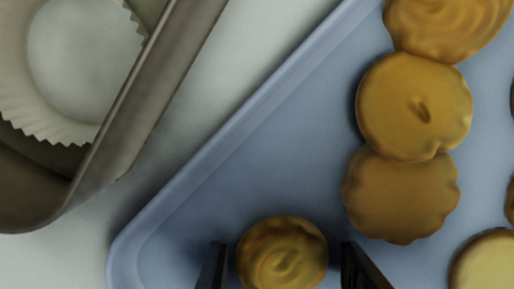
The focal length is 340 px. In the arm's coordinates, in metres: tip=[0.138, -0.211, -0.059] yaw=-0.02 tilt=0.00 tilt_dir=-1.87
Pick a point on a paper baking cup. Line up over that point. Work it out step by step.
Paper baking cup: at (79, 41)
Going straight down, the gripper lands at: (282, 256)
Error right in the image ≈ -0.081 m
Error up in the image ≈ 0.090 m
Image right, in the arm's axes = (cos(yaw), sin(yaw)) = (cos(-0.02), sin(-0.02)) = (1.000, -0.020)
Image up, in the arm's axes = (-sin(yaw), cos(yaw)) = (0.020, 1.000)
Move = error right · image right + error up · image up = -0.081 · (1.000, -0.020) + 0.090 · (0.020, 1.000) = (-0.079, 0.092) m
New position = tip + move = (0.138, -0.211) + (-0.079, 0.092) = (0.059, -0.119) m
Length of the move = √((-0.079)² + 0.092²) = 0.121 m
Already lined up (within 0.02 m)? 0.121 ≥ 0.02, so no
